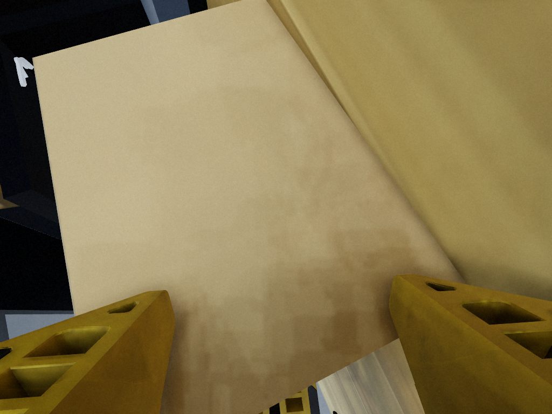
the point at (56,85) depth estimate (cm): 15.2
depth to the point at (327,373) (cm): 9.9
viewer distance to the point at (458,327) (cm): 6.2
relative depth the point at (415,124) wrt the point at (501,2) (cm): 3.8
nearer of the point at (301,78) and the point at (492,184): point at (492,184)
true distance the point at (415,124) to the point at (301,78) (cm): 7.0
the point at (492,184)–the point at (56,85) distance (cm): 18.7
